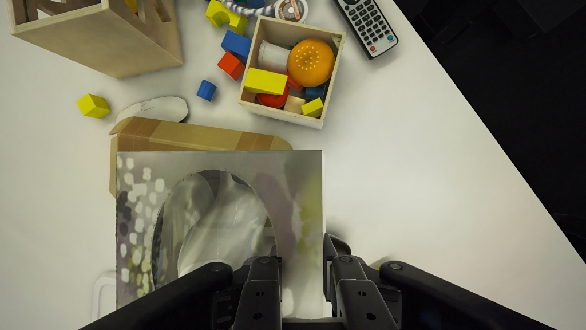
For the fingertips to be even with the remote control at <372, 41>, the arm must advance 198 mm.
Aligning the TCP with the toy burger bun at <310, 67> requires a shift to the right.
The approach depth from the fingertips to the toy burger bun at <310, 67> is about 177 mm.
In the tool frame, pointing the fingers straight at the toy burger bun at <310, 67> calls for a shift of 20 mm right and 195 mm up.
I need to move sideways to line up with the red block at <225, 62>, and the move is 117 mm left.
